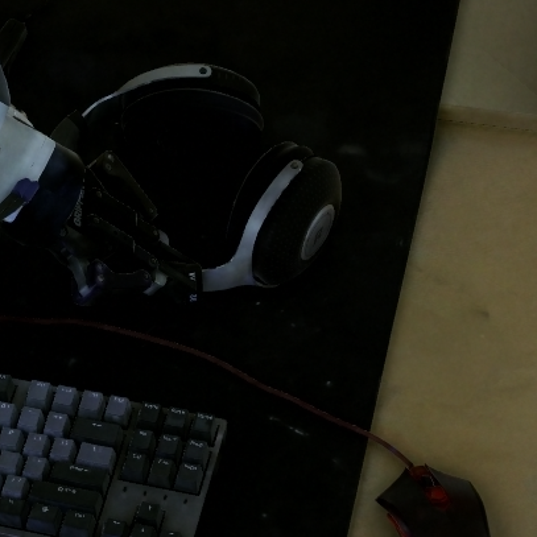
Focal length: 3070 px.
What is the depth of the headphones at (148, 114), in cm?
232.2
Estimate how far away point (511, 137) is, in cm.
241.4
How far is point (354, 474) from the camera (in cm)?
216.3
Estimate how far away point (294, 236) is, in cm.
223.6
